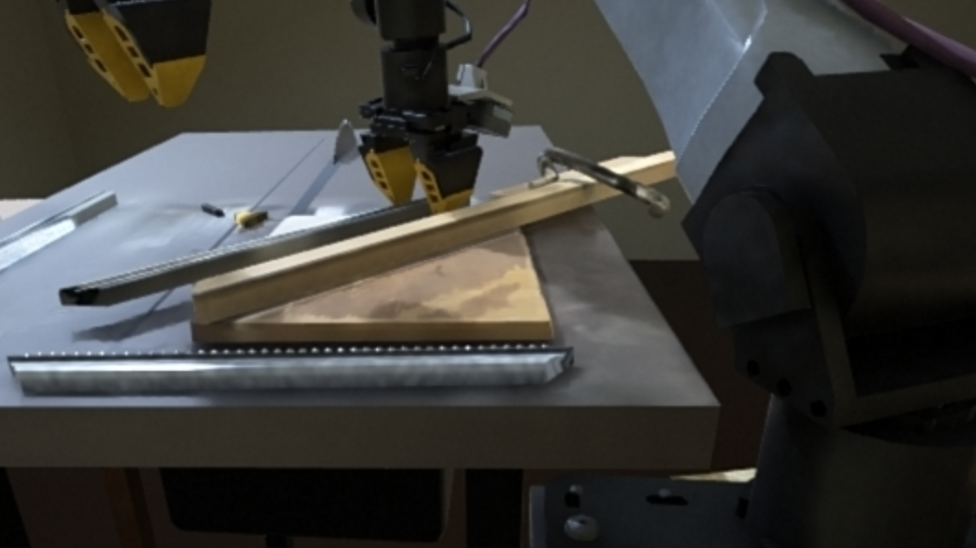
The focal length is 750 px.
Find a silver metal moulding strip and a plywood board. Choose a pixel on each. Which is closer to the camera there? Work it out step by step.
Silver metal moulding strip: pixel (473, 364), depth ≈ 41.9 cm
Plywood board: pixel (316, 297), depth ≈ 51.1 cm
Compare the depths: 41.9 < 51.1
Closer: silver metal moulding strip
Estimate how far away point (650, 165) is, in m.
0.779
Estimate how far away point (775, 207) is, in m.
0.204
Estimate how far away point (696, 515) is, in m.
0.272
